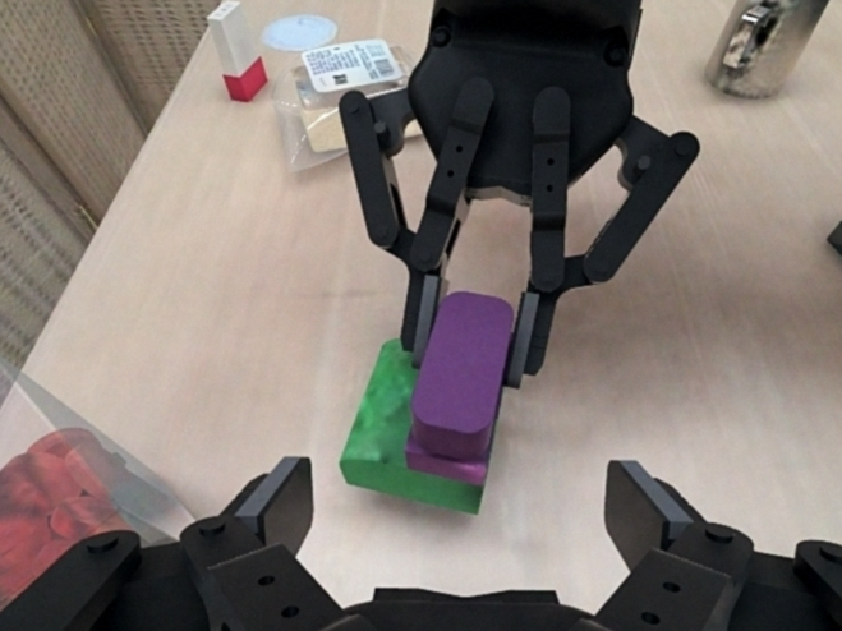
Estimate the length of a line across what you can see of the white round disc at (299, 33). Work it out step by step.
Real size ≈ 7.7 cm
Opposite edges: (261, 33), (337, 33)
Size in the image = 337 − 261 = 76 px
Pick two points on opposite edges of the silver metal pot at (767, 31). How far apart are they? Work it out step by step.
Real size ≈ 6.8 cm
Opposite edges: (727, 19), (800, 56)
Size in the image = √((800 − 727)² + (56 − 19)²) = 82 px
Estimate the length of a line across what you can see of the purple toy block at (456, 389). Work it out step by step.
Real size ≈ 7.1 cm
Opposite edges: (440, 476), (476, 292)
Size in the image = √((476 − 440)² + (476 − 292)²) = 187 px
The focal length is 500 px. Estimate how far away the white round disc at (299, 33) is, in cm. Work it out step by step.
Depth = focal length × real size / size in the image = 500 × 7.7 / 76 = 50.7 cm
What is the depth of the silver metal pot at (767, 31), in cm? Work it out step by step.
Depth = focal length × real size / size in the image = 500 × 6.8 / 82 = 41.5 cm
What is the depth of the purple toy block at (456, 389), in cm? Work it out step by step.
Depth = focal length × real size / size in the image = 500 × 7.1 / 187 = 19.0 cm
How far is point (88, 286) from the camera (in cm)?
32.9
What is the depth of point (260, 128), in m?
0.42
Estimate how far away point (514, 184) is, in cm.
18.5
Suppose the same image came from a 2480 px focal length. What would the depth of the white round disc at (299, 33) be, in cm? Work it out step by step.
Depth = focal length × real size / size in the image = 2480 × 7.7 / 76 = 251.3 cm
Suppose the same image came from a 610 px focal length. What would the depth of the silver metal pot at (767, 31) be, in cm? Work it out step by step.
Depth = focal length × real size / size in the image = 610 × 6.8 / 82 = 50.6 cm
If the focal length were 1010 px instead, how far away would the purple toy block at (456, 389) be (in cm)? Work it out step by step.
Depth = focal length × real size / size in the image = 1010 × 7.1 / 187 = 38.3 cm
